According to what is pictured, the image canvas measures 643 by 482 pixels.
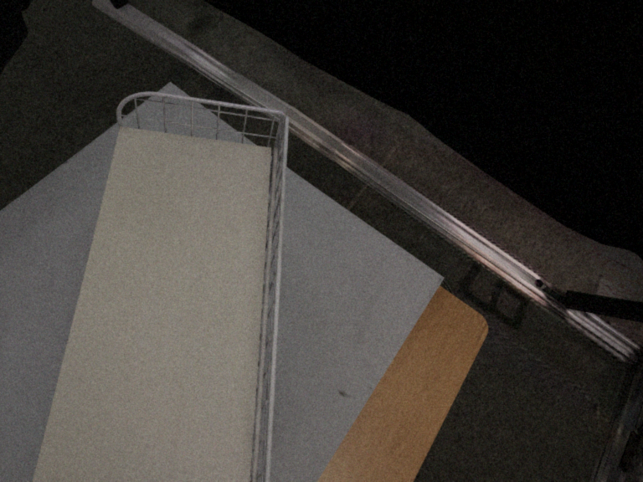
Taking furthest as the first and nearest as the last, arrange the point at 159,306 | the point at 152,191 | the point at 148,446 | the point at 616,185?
the point at 616,185 > the point at 152,191 > the point at 159,306 > the point at 148,446

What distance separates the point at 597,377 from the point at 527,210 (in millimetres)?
550

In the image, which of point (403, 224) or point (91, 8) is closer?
point (403, 224)

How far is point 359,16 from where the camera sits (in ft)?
4.407

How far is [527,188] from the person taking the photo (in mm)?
1405

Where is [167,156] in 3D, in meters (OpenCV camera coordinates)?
(-0.146, -0.080, 0.488)

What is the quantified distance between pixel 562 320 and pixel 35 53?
5.736 feet

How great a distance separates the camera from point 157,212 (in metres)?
0.459

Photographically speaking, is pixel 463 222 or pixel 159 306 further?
pixel 463 222

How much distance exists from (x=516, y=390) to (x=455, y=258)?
1.314ft

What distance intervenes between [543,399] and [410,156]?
825mm

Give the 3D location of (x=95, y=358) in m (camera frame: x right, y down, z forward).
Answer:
(-0.171, 0.089, 0.392)

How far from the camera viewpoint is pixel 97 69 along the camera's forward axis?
5.126 ft

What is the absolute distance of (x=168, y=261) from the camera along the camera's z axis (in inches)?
17.32

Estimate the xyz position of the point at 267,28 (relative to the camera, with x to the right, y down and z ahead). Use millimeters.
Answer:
(-163, -644, 1548)

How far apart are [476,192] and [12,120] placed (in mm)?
1380

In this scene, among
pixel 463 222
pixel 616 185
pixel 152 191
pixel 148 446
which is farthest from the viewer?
pixel 463 222

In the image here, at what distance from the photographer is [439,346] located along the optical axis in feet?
2.299

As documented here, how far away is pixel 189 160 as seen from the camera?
49.2 cm

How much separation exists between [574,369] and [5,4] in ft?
4.901

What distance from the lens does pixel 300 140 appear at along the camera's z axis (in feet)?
5.249

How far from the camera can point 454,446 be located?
4.101 feet

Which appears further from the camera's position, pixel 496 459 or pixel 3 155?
pixel 3 155
